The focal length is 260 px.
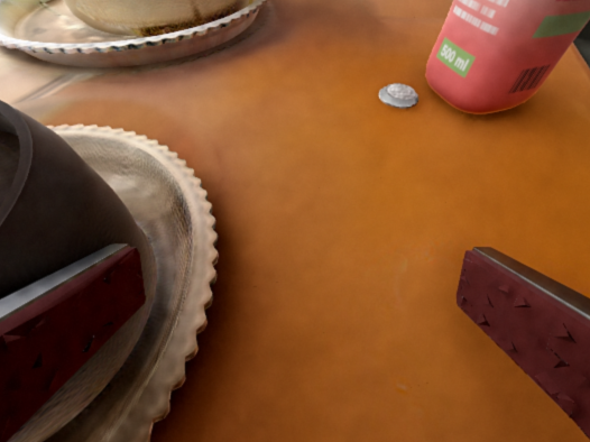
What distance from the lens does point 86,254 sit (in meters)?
0.065

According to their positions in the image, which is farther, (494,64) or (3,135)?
(494,64)

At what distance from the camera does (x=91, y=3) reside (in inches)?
7.75

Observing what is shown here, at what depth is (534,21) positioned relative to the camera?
0.114m

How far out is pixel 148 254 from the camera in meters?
0.099

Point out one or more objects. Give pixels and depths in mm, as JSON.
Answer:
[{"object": "white saucer", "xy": [5, 20], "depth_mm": 219}]

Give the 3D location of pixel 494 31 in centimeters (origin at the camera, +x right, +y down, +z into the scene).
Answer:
(9.9, -9.4, 12.4)

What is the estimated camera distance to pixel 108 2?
19.3 cm

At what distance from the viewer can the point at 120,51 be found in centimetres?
17.1

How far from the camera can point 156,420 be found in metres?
0.066

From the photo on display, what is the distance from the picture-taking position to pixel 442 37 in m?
0.152

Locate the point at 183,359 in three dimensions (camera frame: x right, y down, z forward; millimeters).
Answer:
(-29, 37, 72)

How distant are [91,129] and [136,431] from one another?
126 millimetres

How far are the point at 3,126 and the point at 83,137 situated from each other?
4.7cm

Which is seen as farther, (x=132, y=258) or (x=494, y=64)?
(x=494, y=64)

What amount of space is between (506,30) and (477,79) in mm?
23

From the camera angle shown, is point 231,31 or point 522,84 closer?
point 522,84

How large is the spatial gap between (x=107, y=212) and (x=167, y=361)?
44mm
